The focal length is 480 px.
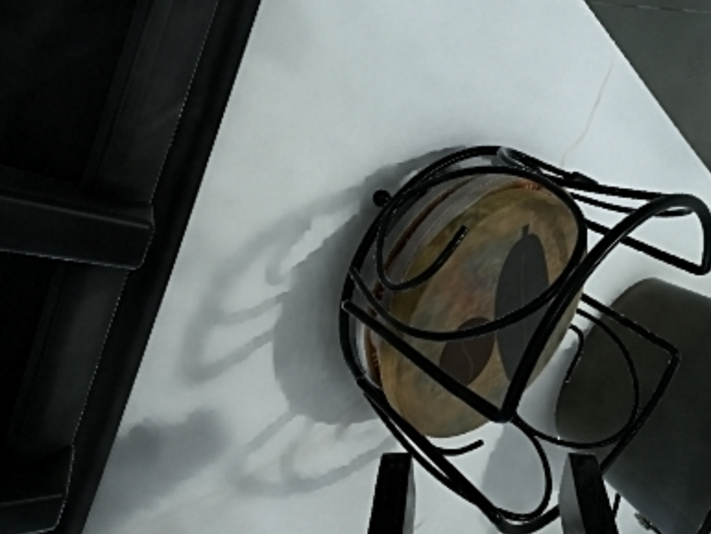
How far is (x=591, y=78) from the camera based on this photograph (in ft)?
0.638

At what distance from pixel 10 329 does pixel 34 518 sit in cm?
4.3

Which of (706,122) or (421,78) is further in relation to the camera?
(706,122)

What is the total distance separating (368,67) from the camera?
14.3cm

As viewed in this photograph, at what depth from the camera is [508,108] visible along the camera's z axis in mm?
177

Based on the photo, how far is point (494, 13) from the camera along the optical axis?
156 millimetres

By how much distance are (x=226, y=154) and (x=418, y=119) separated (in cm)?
6.2

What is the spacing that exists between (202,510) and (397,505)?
0.341ft

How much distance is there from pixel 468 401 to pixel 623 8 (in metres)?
0.676

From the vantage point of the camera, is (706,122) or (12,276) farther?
(706,122)

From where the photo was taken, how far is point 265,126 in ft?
0.445

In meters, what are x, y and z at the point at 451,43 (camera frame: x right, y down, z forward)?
(0.033, -0.072, 0.153)

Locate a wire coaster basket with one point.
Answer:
(562, 285)

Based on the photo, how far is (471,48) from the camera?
6.20 inches

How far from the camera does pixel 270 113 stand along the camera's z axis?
0.135m

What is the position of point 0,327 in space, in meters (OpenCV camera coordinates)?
(-0.077, 0.014, 0.131)

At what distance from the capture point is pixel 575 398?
0.958 feet

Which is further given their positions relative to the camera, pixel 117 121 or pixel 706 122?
pixel 706 122
